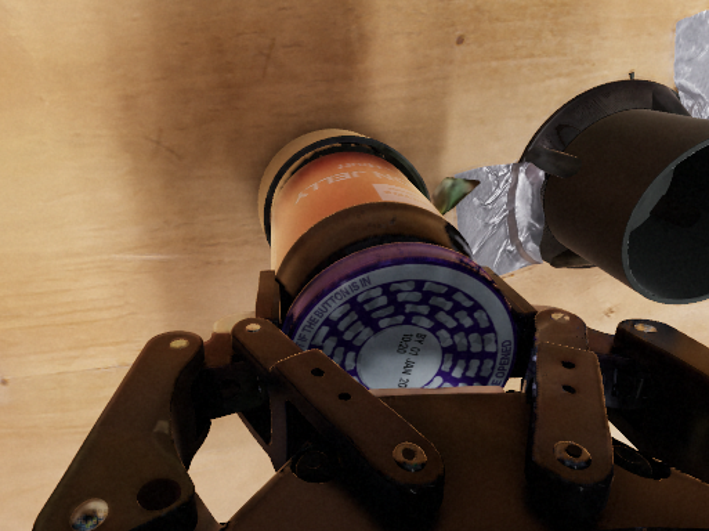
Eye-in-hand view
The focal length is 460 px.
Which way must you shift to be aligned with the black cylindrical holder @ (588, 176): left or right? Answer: right
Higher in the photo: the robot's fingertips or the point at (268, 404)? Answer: the robot's fingertips
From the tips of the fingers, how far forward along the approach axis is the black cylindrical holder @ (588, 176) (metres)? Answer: 0.053
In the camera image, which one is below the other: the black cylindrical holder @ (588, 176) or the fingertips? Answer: the fingertips
